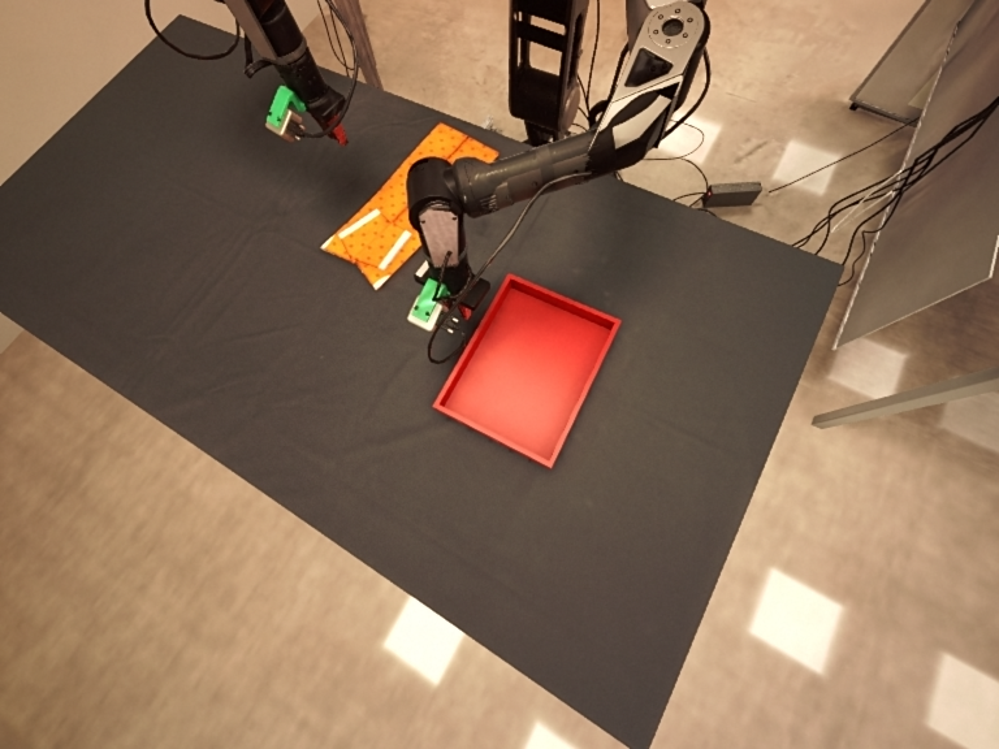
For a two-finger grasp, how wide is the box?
It's about 8.8 in across.
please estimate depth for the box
Depth: 27.9 in.
